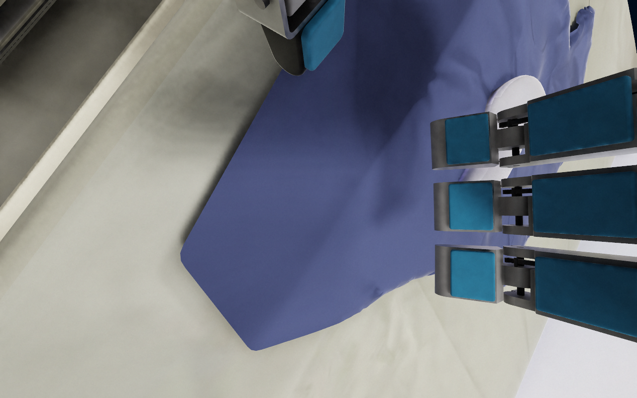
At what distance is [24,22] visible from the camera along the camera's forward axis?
0.20 m

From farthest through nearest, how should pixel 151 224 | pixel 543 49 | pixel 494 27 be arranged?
pixel 543 49
pixel 494 27
pixel 151 224

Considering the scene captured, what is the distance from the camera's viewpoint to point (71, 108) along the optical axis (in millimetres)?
421

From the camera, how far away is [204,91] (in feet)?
0.42

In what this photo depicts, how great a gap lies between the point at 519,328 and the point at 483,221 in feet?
2.33

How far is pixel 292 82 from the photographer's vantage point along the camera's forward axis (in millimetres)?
141

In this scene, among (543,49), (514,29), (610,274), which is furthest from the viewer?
(543,49)

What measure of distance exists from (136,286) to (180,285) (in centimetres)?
1.9

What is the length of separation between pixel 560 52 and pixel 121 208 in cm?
47.5

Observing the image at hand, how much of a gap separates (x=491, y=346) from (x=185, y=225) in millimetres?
607

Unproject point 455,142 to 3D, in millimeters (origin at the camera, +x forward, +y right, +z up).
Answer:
(141, 66, 27)

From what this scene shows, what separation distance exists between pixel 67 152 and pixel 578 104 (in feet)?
0.82

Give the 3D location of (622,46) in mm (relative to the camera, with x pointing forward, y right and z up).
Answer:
(640, 663, 333)

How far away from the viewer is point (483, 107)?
26.8 centimetres

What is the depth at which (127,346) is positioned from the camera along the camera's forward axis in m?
0.13

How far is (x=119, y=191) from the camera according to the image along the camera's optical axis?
118 mm

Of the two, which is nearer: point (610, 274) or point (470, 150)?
point (610, 274)

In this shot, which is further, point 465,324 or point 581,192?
point 465,324

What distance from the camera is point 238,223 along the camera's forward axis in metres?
0.14

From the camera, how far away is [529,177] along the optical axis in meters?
0.13

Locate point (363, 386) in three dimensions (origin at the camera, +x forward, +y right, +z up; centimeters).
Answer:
(28.0, 4.2, -17.9)

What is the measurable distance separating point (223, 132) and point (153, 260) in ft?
0.22

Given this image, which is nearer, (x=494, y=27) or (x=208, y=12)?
(x=208, y=12)
